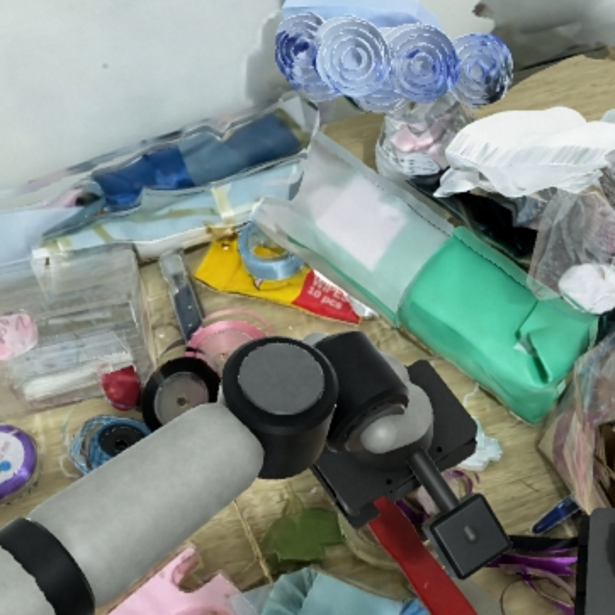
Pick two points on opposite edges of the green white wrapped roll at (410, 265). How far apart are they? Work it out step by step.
True size: about 27.1 cm
Edges: (299, 188), (568, 375)
Size in pixels = sqrt((568 - 299)^2 + (375 - 188)^2) = 328 px
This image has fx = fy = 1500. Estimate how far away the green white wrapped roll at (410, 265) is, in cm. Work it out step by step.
Depth = focal length * true size / size in pixels = 1500 * 27.1 / 328 = 123.9 cm
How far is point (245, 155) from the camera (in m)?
1.332
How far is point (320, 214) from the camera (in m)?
1.207
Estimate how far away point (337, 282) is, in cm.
123.7
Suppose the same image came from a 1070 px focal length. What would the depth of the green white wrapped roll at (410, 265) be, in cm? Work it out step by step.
Depth = focal length * true size / size in pixels = 1070 * 27.1 / 328 = 88.4 cm
